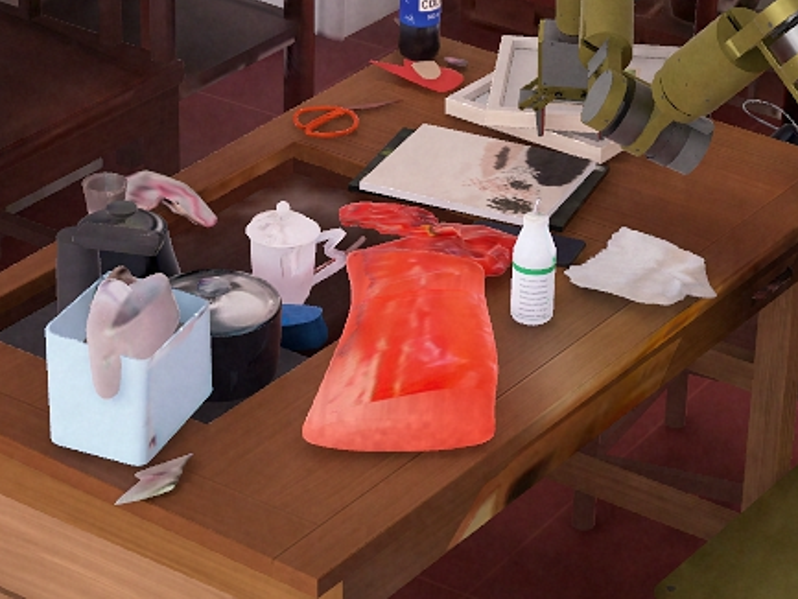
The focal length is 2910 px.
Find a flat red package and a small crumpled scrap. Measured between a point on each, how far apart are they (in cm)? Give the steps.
Flat red package: at (435, 327), depth ≈ 345.5 cm
Small crumpled scrap: at (168, 470), depth ≈ 323.0 cm
Offset across the image ≈ 33.3 cm
Depth offset = 345.5 - 323.0 = 22.5 cm
Straight-line distance = √(offset across the image² + depth offset²) = √(33.3² + 22.5²) = 40.2 cm
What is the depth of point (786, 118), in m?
4.45
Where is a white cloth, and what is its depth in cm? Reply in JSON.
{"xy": [638, 253], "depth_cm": 371.4}
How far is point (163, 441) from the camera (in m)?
3.29
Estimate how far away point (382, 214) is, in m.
3.74
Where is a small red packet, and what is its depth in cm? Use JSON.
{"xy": [446, 82], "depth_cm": 418.7}
